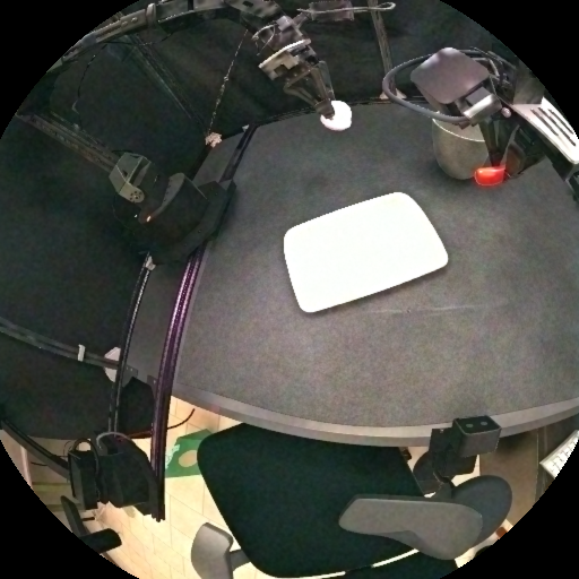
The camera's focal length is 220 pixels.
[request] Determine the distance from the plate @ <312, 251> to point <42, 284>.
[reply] 48.4 centimetres
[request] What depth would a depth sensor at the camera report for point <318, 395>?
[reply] 24.0 centimetres
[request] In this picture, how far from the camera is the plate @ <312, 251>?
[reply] 31.7 centimetres
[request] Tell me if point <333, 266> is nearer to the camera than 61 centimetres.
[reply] yes
